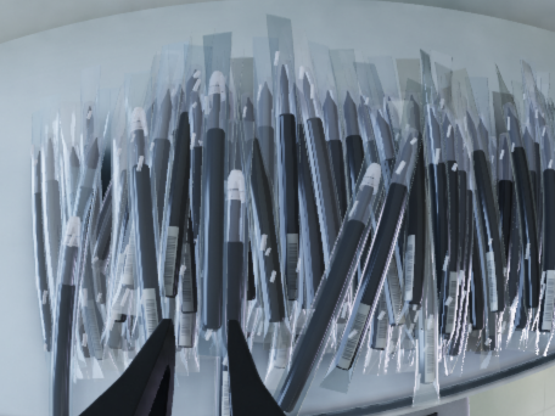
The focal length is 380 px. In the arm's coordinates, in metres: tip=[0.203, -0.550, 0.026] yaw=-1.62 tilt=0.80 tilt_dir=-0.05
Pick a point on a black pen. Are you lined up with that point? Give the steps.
Black pen: at (214, 305)
Where the gripper would land if lowered vertically: (207, 323)
Error right in the image ≈ 0.003 m
Error up in the image ≈ 0.007 m
Image right, in the arm's axes = (cos(yaw), sin(yaw)) = (cos(-1.62), sin(-1.62)) = (-0.049, -0.999)
Image up, in the arm's axes = (-sin(yaw), cos(yaw)) = (0.999, -0.049)
Move = error right × image right + error up × image up = 0.003 × (-0.049, -0.999) + 0.007 × (0.999, -0.049) = (0.007, -0.003) m
Goal = tip + move = (0.203, -0.550) + (0.007, -0.003) = (0.210, -0.553) m
Length of the move = √(0.007² + (-0.003)²) = 0.008 m
Lined up (within 0.02 m)? 0.008 < 0.02, so yes
